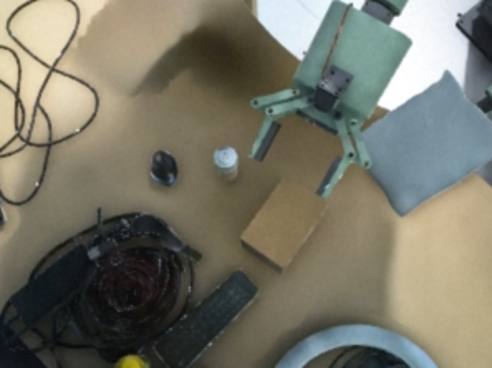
The physical width of the dark cable coil at pixel (116, 266) comes out to 118 mm.
